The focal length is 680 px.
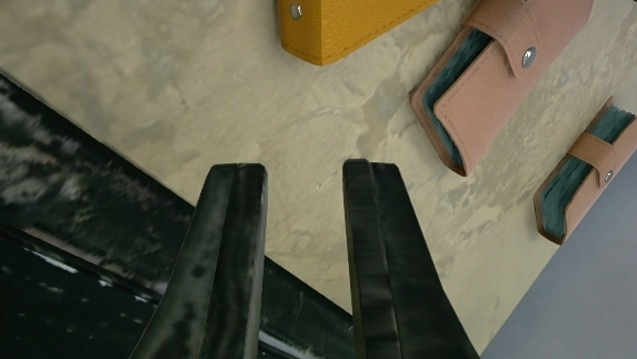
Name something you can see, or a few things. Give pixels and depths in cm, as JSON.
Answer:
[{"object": "pink card holder", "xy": [473, 91], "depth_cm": 30.8}]

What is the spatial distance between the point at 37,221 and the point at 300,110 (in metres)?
0.10

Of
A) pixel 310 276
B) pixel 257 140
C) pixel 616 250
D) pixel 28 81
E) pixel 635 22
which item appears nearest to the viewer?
pixel 28 81

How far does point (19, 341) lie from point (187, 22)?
0.11 m

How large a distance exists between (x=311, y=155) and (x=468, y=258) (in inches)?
9.28

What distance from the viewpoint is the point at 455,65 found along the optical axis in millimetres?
309

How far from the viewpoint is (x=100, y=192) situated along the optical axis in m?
0.22

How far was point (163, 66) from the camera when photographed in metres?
0.20

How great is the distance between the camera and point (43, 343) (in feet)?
0.69

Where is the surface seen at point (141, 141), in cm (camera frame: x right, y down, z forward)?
(-5.4, -1.2, 20.7)

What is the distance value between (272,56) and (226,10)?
0.096 ft

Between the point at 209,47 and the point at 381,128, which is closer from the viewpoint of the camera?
the point at 209,47

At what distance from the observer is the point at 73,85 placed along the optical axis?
0.18m

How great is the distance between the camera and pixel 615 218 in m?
0.70

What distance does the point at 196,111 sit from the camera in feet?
0.71

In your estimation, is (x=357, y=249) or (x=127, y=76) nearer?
(x=357, y=249)

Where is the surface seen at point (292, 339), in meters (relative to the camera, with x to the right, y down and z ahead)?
(-0.014, 0.087, 0.365)

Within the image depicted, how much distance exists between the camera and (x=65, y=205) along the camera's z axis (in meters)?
0.21
